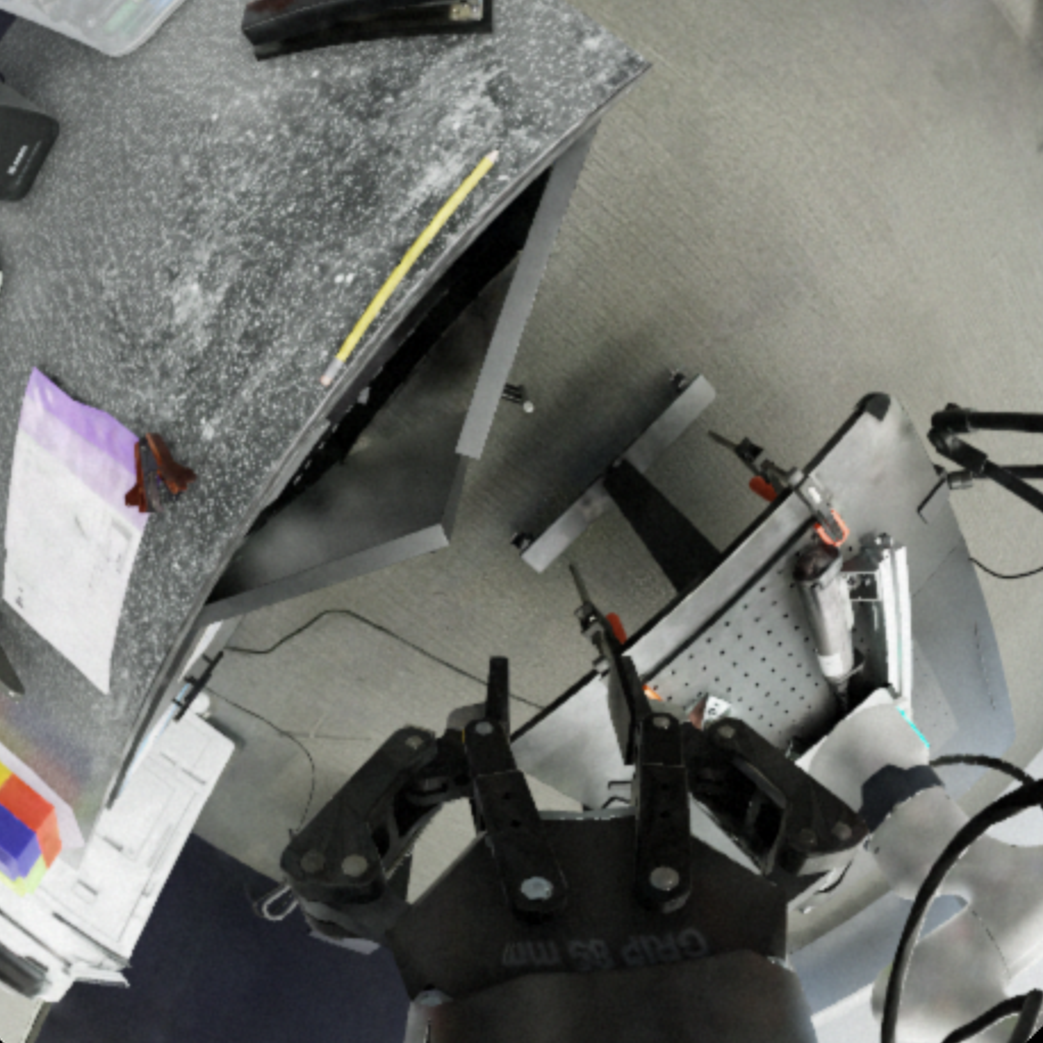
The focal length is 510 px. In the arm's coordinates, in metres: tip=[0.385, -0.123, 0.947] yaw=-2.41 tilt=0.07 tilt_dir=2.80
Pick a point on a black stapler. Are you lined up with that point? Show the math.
Black stapler: at (283, 14)
Going straight down, the gripper lands at: (507, 392)
Gap right in the image ≈ -0.155 m
Gap up in the image ≈ 0.347 m
Image right, in the arm's axes = (cos(yaw), sin(yaw)) = (cos(-2.41), sin(-2.41)) = (-0.744, -0.668)
Image up, in the arm's axes = (-sin(yaw), cos(yaw)) = (0.668, -0.744)
Move = gap right × image right + gap up × image up = -0.155 × (-0.744, -0.668) + 0.347 × (0.668, -0.744) = (0.347, -0.155) m
Target = tip + move = (0.385, -0.123) + (0.347, -0.155) = (0.732, -0.278) m
Length of the move = √(0.347² + (-0.155)²) = 0.380 m
Lined up (within 0.02 m)? 0.380 ≥ 0.02, so no
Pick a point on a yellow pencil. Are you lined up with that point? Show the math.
Yellow pencil: at (447, 206)
Going straight down, the gripper lands at: (507, 392)
Gap right in the image ≈ -0.051 m
Gap up in the image ≈ 0.204 m
Image right, in the arm's axes = (cos(yaw), sin(yaw)) = (cos(-2.41), sin(-2.41)) = (-0.744, -0.668)
Image up, in the arm's axes = (-sin(yaw), cos(yaw)) = (0.668, -0.744)
Move = gap right × image right + gap up × image up = -0.051 × (-0.744, -0.668) + 0.204 × (0.668, -0.744) = (0.174, -0.118) m
Target = tip + move = (0.385, -0.123) + (0.174, -0.118) = (0.559, -0.241) m
Length of the move = √(0.174² + (-0.118)²) = 0.210 m
Lined up (within 0.02 m)? 0.210 ≥ 0.02, so no
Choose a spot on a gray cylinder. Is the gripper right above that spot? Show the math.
Gray cylinder: at (820, 618)
Going straight down, the gripper lands at: (507, 392)
Gap right in the image ≈ 0.301 m
Gap up in the image ≈ -0.130 m
Image right, in the arm's axes = (cos(yaw), sin(yaw)) = (cos(-2.41), sin(-2.41)) = (-0.744, -0.668)
Image up, in the arm's axes = (-sin(yaw), cos(yaw)) = (0.668, -0.744)
Move = gap right × image right + gap up × image up = 0.301 × (-0.744, -0.668) + (-0.130) × (0.668, -0.744) = (-0.311, -0.104) m
Target = tip + move = (0.385, -0.123) + (-0.311, -0.104) = (0.074, -0.227) m
Length of the move = √((-0.311)² + (-0.104)²) = 0.328 m
Lined up (within 0.02 m)? 0.328 ≥ 0.02, so no
